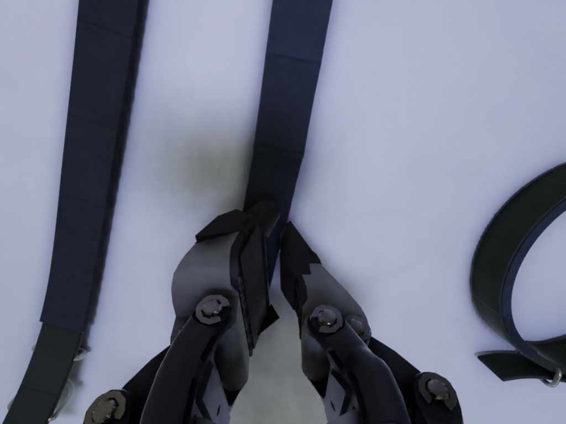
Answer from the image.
I'd like the distance from the camera to the straight black dog collar at (82, 242). Answer: 13.2 centimetres
I'd like the distance from the camera to the surface at (392, 97). Answer: 12.3 centimetres
I'd like the distance from the camera to the coiled black dog collar at (529, 202). Answer: 13.0 centimetres
I'd like the distance from the camera to the surface at (130, 57). Answer: 10.9 centimetres
I'd like the distance from the camera to the surface at (547, 112). Answer: 12.8 centimetres
I'd like the distance from the camera to the surface at (160, 360). Answer: 8.3 centimetres
Measure the straight-line distance from the surface at (41, 155) to the straight black dog collar at (82, 242). Answer: 4.1 centimetres
